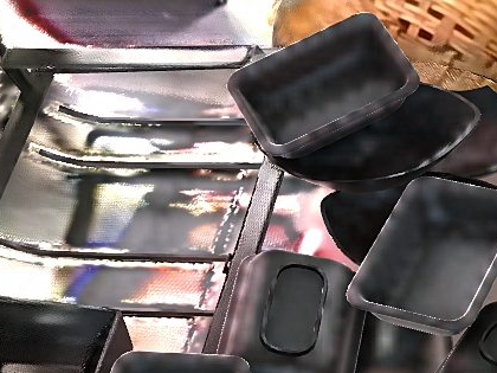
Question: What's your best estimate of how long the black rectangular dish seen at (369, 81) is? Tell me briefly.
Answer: Roughly 3.6 inches at its longest.

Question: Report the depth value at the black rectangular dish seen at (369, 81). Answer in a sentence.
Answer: That's 30.6 inches.

